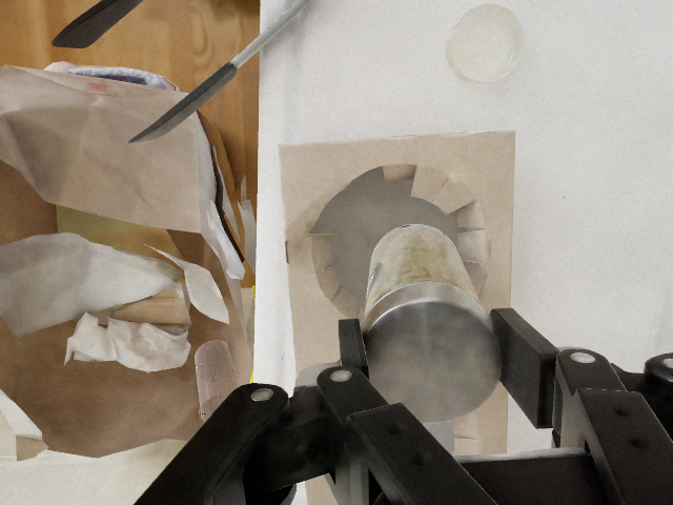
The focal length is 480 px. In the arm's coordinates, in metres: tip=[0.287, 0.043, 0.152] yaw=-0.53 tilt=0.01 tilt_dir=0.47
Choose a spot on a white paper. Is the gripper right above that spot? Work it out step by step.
White paper: at (57, 274)
Going straight down, the gripper lands at: (389, 276)
Error right in the picture ≈ -0.292 m
Error up in the picture ≈ -0.044 m
Picture right, in the arm's axes = (cos(yaw), sin(yaw)) = (cos(-0.53), sin(-0.53)) = (0.863, -0.506)
Picture up, in the arm's axes = (-sin(yaw), cos(yaw)) = (0.506, 0.863)
Move = error right × picture right + error up × picture up = -0.292 × (0.863, -0.506) + (-0.044) × (0.506, 0.863) = (-0.274, 0.110) m
Goal = tip + move = (0.287, 0.043) + (-0.274, 0.110) = (0.013, 0.153) m
Distance to move = √((-0.274)² + 0.110²) = 0.295 m
Lined up (within 0.02 m)? 0.295 ≥ 0.02, so no
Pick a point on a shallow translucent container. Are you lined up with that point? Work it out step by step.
Shallow translucent container: at (472, 42)
Going straight down, the gripper lands at: (389, 276)
Error right in the picture ≈ 0.064 m
Error up in the picture ≈ 0.116 m
Picture right, in the arm's axes = (cos(yaw), sin(yaw)) = (cos(-0.53), sin(-0.53)) = (0.863, -0.506)
Picture up, in the arm's axes = (-sin(yaw), cos(yaw)) = (0.506, 0.863)
Move = error right × picture right + error up × picture up = 0.064 × (0.863, -0.506) + 0.116 × (0.506, 0.863) = (0.114, 0.068) m
Goal = tip + move = (0.287, 0.043) + (0.114, 0.068) = (0.401, 0.111) m
Distance to move = √(0.114² + 0.068²) = 0.133 m
Lined up (within 0.02 m)? 0.133 ≥ 0.02, so no
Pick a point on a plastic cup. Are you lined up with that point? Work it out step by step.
Plastic cup: at (208, 365)
Going straight down, the gripper lands at: (389, 276)
Error right in the picture ≈ -0.163 m
Error up in the picture ≈ -0.164 m
Picture right, in the arm's axes = (cos(yaw), sin(yaw)) = (cos(-0.53), sin(-0.53)) = (0.863, -0.506)
Picture up, in the arm's axes = (-sin(yaw), cos(yaw)) = (0.506, 0.863)
Move = error right × picture right + error up × picture up = -0.163 × (0.863, -0.506) + (-0.164) × (0.506, 0.863) = (-0.224, -0.059) m
Goal = tip + move = (0.287, 0.043) + (-0.224, -0.059) = (0.063, -0.016) m
Distance to move = √((-0.224)² + (-0.059)²) = 0.232 m
Lined up (within 0.02 m)? 0.232 ≥ 0.02, so no
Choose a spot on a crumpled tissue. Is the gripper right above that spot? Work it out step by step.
Crumpled tissue: at (129, 342)
Going straight down, the gripper lands at: (389, 276)
Error right in the picture ≈ -0.246 m
Error up in the picture ≈ -0.132 m
Picture right, in the arm's axes = (cos(yaw), sin(yaw)) = (cos(-0.53), sin(-0.53)) = (0.863, -0.506)
Picture up, in the arm's axes = (-sin(yaw), cos(yaw)) = (0.506, 0.863)
Move = error right × picture right + error up × picture up = -0.246 × (0.863, -0.506) + (-0.132) × (0.506, 0.863) = (-0.279, 0.011) m
Goal = tip + move = (0.287, 0.043) + (-0.279, 0.011) = (0.008, 0.054) m
Distance to move = √((-0.279)² + 0.011²) = 0.279 m
Lined up (within 0.02 m)? 0.279 ≥ 0.02, so no
